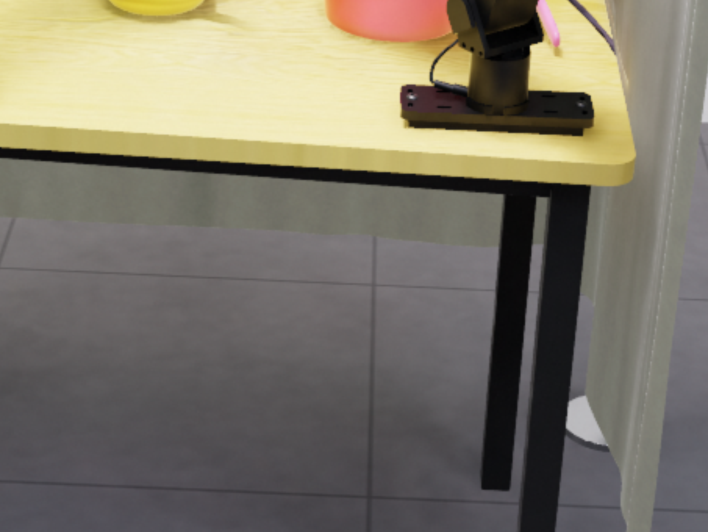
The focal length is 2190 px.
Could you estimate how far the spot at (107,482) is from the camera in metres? approximately 2.97 m
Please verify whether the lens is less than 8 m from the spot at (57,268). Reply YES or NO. YES
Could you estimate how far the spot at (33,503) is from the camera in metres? approximately 2.92 m
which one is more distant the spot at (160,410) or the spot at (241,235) the spot at (241,235)
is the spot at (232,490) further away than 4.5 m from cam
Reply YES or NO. NO
